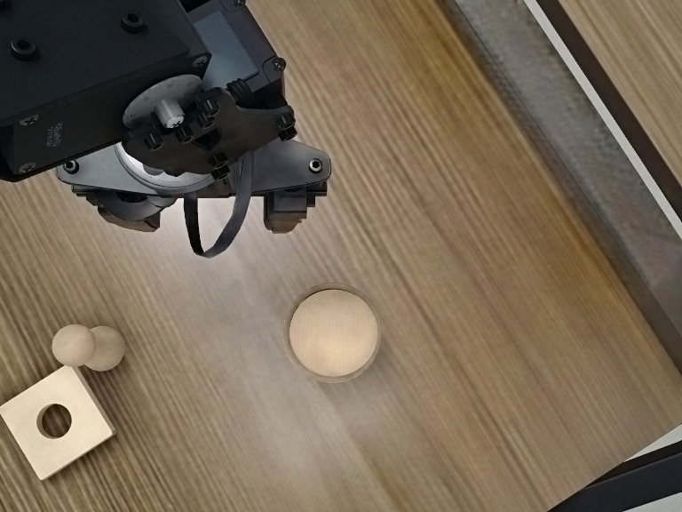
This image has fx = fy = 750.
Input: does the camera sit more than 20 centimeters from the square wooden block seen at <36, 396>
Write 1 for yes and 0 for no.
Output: 1
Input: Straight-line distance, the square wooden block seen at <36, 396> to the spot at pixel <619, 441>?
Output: 31.7 centimeters.
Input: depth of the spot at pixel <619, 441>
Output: 41.8 centimeters.
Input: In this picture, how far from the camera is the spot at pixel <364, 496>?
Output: 40.7 centimeters.
